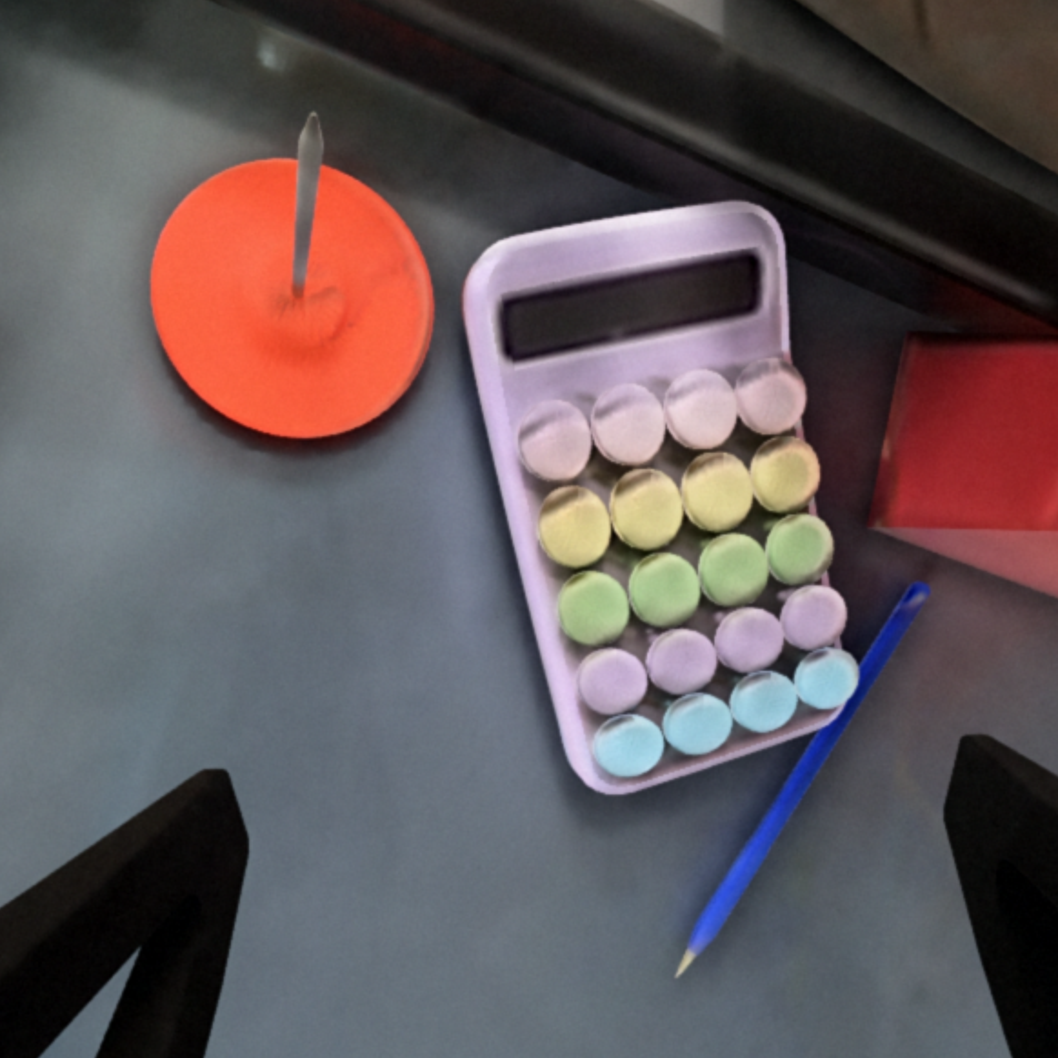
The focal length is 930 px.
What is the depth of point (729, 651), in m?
0.251
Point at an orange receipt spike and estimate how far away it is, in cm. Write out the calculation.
Location: (335, 340)
Edge pixels: (180, 373), (404, 223)
Size in the image = √((404 - 180)² + (373 - 223)²) = 270 px
Actual size ≈ 6.5 cm
Depth = focal length · actual size / size in the image = 930 · 6.5 / 270 = 22.4 cm
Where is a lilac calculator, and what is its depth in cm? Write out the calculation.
Location: (702, 542)
Edge pixels: (611, 218), (720, 763)
Size in the image = √((720 - 611)² + (763 - 218)²) = 556 px
Actual size ≈ 14.4 cm
Depth = focal length · actual size / size in the image = 930 · 14.4 / 556 = 24.1 cm
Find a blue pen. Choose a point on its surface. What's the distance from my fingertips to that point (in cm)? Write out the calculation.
Where the fingertips would meet: pixel (591, 791), depth ≈ 11.6 cm
Blue pen: pixel (895, 631), depth ≈ 28.6 cm
Ahead = object depth - fingertip depth = 28.6 - 11.6 = 17.0 cm
Right of the fingertips ≈ 9.4 cm
Down from the fingertips ≈ -0.9 cm
Total distance = √(ahead² + right² + down²) = √(17.0² + 9.4² + (-0.9)²) = 19.4 cm
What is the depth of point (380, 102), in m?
0.233
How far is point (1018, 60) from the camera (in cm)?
21.2
